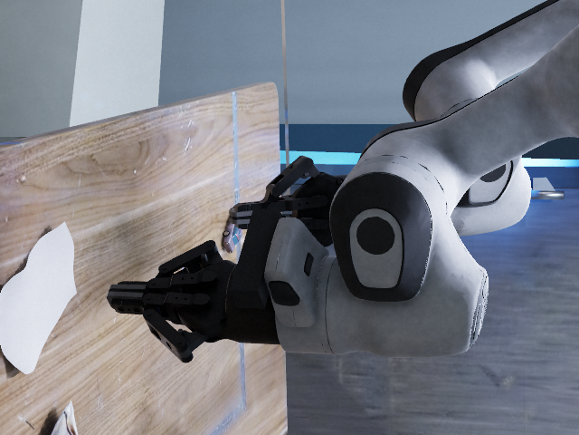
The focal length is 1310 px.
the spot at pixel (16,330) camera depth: 1.27 meters
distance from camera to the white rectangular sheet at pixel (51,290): 1.34 meters
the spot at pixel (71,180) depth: 1.39 meters
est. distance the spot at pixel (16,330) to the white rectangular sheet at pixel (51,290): 0.07 meters
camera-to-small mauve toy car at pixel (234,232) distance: 1.85 meters
